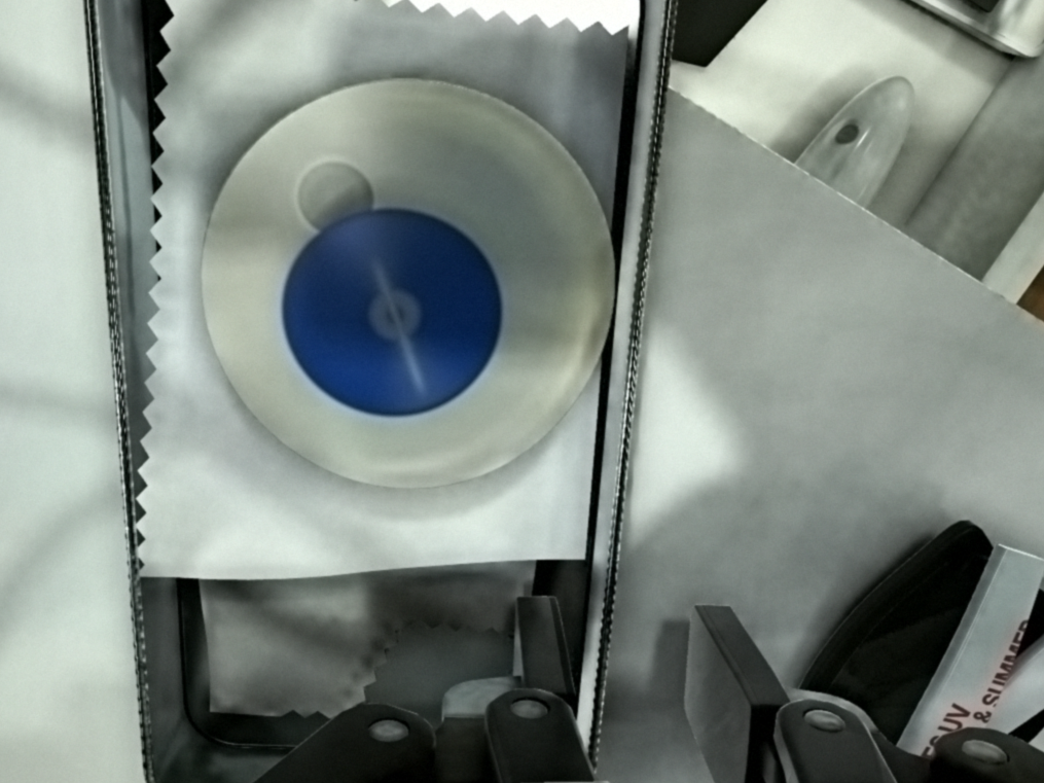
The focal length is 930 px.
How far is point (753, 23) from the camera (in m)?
0.284
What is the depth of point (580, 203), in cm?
12.2
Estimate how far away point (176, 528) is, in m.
0.150
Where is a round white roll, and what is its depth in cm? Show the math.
Pixel: (362, 212)
Edges: (200, 283), (614, 283)
Apparent span = 614 − 200 = 414 px
Real span ≈ 5.6 cm
Depth = focal length × real span / apparent span = 930 × 5.6 / 414 = 12.6 cm
